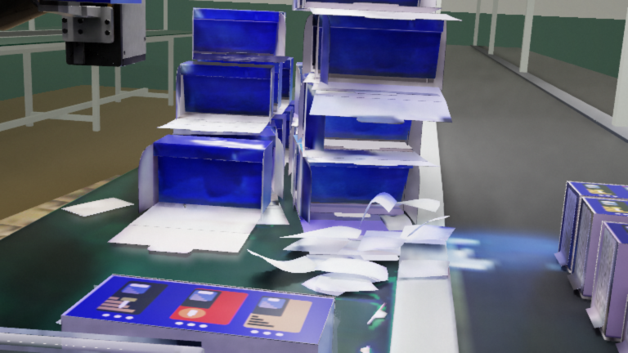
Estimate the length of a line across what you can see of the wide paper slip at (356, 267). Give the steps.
True span ~ 5.7 cm
Opposite edges: (323, 261), (387, 273)
Apparent span = sqrt((387 - 323)**2 + (273 - 261)**2) = 65 px
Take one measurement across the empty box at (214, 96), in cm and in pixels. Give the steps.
True span ~ 13.4 cm
Opposite edges: (175, 95), (273, 99)
Apparent span = sqrt((273 - 175)**2 + (99 - 95)**2) = 98 px
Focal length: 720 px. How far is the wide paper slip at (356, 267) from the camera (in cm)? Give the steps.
Distance from the camera = focal length * true span / apparent span = 720 * 5.7 / 65 = 63.1 cm
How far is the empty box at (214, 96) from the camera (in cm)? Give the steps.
Distance from the camera = focal length * true span / apparent span = 720 * 13.4 / 98 = 98.4 cm
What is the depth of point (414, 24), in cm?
73.7
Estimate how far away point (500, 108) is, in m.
1.927
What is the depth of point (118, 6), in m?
0.562
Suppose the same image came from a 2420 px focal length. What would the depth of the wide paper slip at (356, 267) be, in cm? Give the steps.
Distance from the camera = focal length * true span / apparent span = 2420 * 5.7 / 65 = 212.2 cm
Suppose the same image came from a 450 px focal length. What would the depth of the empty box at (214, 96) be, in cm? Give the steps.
Distance from the camera = focal length * true span / apparent span = 450 * 13.4 / 98 = 61.5 cm
